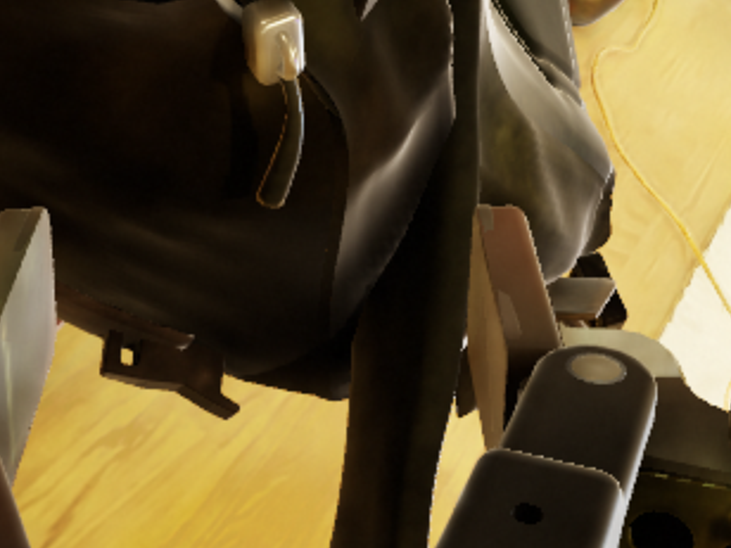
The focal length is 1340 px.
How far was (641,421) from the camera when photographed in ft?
0.414

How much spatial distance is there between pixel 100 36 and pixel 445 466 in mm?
1381

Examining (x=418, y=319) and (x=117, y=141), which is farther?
(x=418, y=319)

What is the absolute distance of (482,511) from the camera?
10.6 centimetres

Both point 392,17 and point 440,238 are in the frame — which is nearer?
point 392,17

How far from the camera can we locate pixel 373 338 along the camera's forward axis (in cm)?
28.8

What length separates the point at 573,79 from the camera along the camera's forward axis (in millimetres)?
439

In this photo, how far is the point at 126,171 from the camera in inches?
8.91

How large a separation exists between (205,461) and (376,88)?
112.8 centimetres

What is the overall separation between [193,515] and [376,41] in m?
1.094

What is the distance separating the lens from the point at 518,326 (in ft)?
0.474

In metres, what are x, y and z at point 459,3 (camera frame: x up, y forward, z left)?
(0.055, 0.271, -0.019)

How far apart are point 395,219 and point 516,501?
6.77 inches

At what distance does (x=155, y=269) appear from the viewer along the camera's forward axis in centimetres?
26.3

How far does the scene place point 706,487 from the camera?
12.8cm

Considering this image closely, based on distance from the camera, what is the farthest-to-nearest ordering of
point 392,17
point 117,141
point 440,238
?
point 440,238 > point 392,17 > point 117,141

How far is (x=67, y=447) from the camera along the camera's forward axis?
1237mm

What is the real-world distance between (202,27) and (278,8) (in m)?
0.012

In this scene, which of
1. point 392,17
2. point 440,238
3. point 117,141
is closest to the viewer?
point 117,141

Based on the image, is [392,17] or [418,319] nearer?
[392,17]

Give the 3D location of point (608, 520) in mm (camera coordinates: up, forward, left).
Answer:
(-19, 107, -19)

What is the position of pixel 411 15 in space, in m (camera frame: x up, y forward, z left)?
(0.048, 0.245, -0.009)

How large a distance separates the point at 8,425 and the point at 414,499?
5.13 inches
